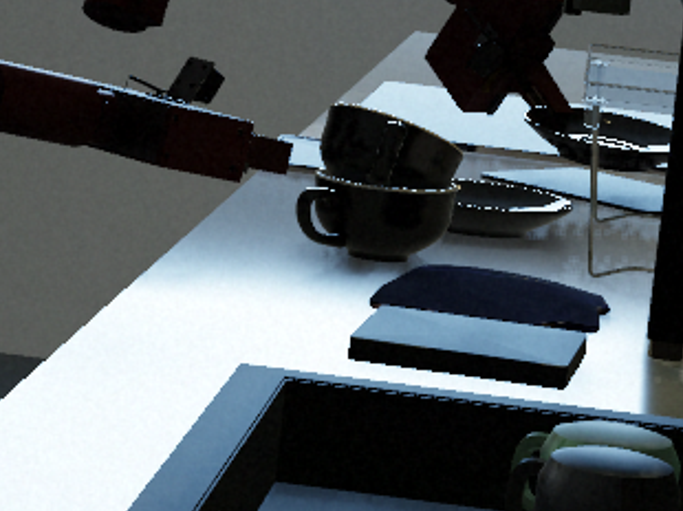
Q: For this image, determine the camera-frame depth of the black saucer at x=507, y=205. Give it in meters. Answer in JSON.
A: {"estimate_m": 2.77}
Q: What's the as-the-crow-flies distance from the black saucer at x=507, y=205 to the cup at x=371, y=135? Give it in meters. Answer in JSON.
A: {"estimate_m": 0.31}
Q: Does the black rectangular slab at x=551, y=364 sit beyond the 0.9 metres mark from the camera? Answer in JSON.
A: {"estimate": true}
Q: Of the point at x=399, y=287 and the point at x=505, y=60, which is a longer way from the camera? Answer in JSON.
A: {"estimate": "point at x=505, y=60"}
